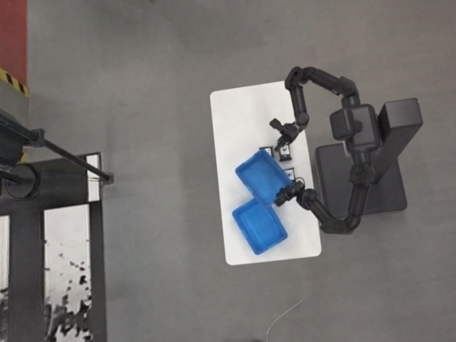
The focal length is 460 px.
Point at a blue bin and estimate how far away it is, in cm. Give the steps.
Location: (264, 188)
Opposite edges: (248, 190), (279, 166)
Span in the image = √((279 − 248)² + (190 − 166)²) = 39 px
Actual span ≈ 24.2 cm
Distance = focal length × actual span ÷ span in the image = 460 × 24.2 ÷ 39 = 285.4 cm
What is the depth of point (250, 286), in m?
3.577
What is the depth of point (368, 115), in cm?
235.0
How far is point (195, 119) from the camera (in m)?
3.998
